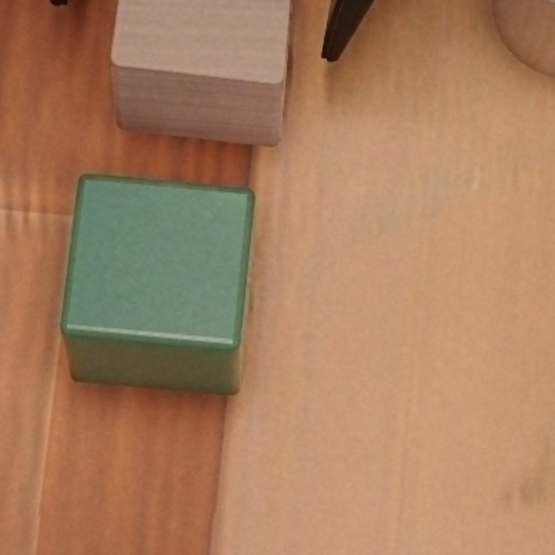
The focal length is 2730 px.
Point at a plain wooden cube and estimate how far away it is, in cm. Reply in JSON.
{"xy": [170, 52], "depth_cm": 45.8}
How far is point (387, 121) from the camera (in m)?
0.489
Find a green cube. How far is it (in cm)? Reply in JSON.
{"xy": [196, 267], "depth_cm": 44.7}
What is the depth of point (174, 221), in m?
0.450
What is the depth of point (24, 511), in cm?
46.2
